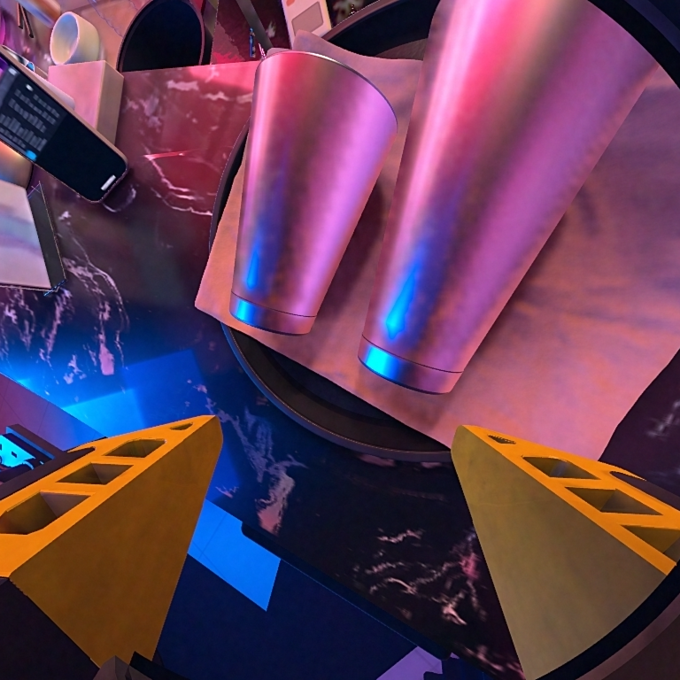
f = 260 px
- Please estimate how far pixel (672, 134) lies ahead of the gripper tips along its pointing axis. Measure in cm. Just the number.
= 9.7
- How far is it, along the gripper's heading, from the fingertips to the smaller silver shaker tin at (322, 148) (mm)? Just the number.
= 87
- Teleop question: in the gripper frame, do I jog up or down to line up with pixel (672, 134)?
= up
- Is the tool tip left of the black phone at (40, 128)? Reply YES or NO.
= NO
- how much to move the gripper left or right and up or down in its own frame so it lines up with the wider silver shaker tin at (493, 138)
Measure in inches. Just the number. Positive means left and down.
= -2.2, -3.8
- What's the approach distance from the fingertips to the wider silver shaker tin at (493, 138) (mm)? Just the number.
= 53
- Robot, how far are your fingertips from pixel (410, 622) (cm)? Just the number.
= 22.4
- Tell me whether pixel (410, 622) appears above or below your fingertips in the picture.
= below
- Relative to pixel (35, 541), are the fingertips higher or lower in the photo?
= higher
